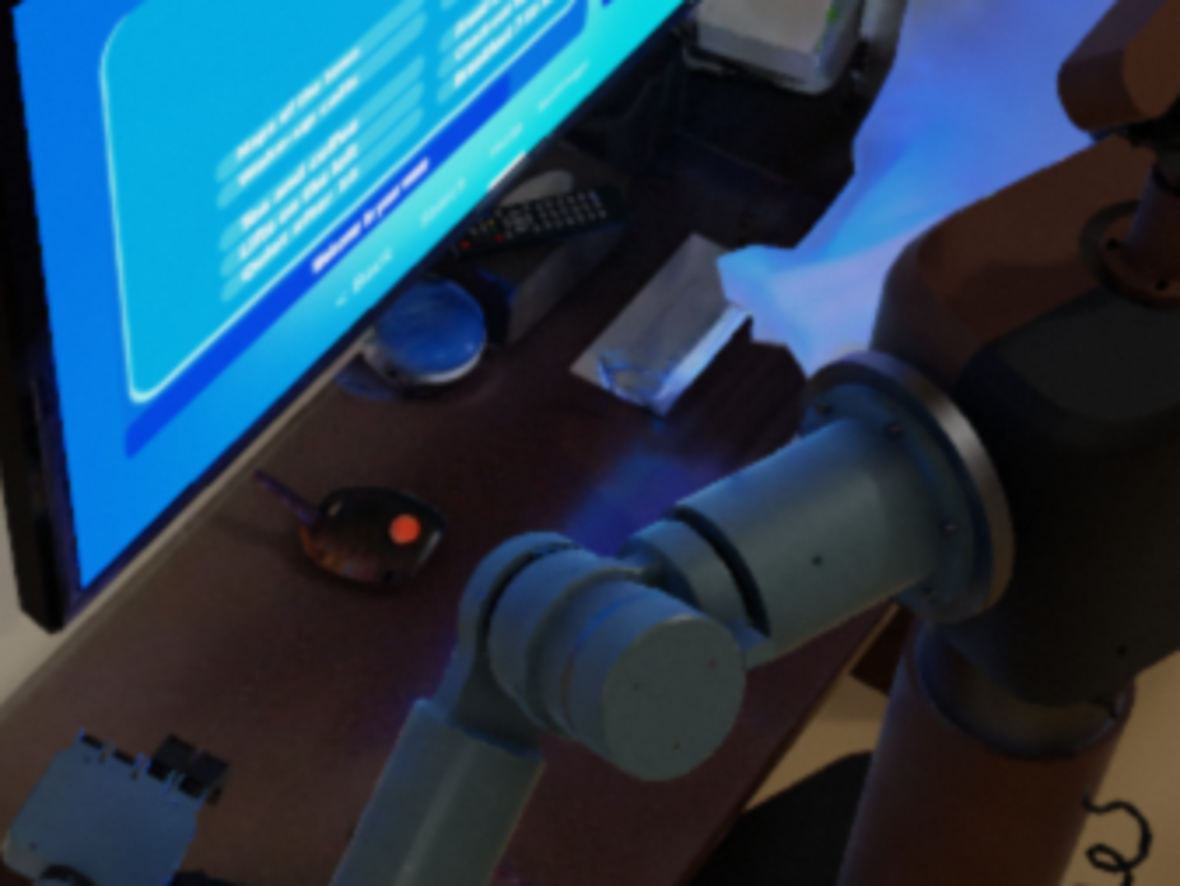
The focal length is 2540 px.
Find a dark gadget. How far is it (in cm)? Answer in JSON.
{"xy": [393, 541], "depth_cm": 207.1}
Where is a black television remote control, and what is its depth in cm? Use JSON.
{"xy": [604, 211], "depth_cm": 223.7}
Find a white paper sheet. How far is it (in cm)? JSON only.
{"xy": [646, 369], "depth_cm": 223.7}
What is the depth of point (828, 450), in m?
1.435
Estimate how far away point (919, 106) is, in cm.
213.4
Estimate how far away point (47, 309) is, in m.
1.536
